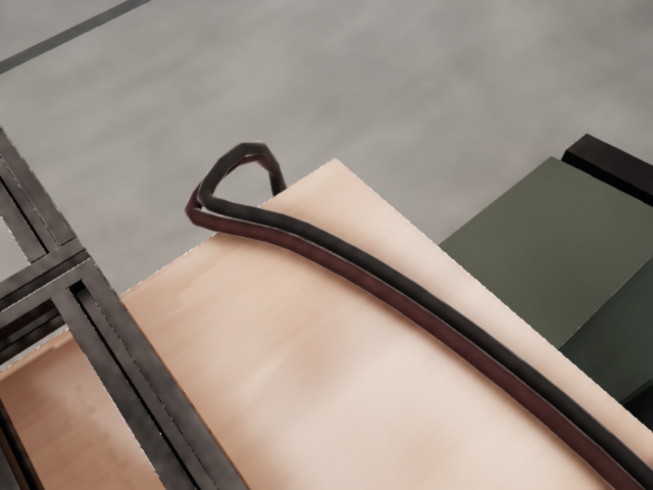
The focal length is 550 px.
- distance from camera to the point at 270,68: 1.47 m.
- est. distance the point at 509,115 to the point at 537,135: 0.09 m.
- the point at 537,135 depth: 1.30 m.
- the point at 509,115 depth: 1.34 m.
- depth separation the point at 540,190 to the point at 472,77: 0.39 m.
- the point at 38,334 depth: 0.21 m.
- the point at 550,72 depth value: 1.42 m.
